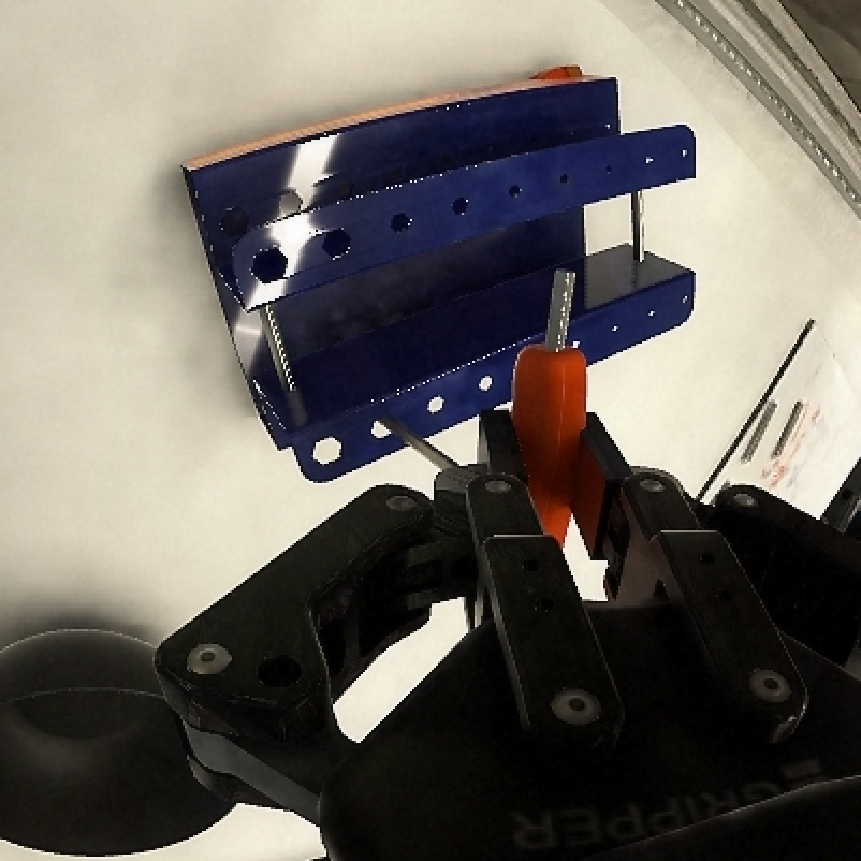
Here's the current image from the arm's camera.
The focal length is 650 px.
Is the gripper going to be short of the blue metal bracket at x=421, y=267 even after moving 10 in in the direction it points?
no
Lining up with the blue metal bracket at x=421, y=267 — what's the left/right and up/down move for the gripper? Roughly is fine.
1 in left, then 1 in up
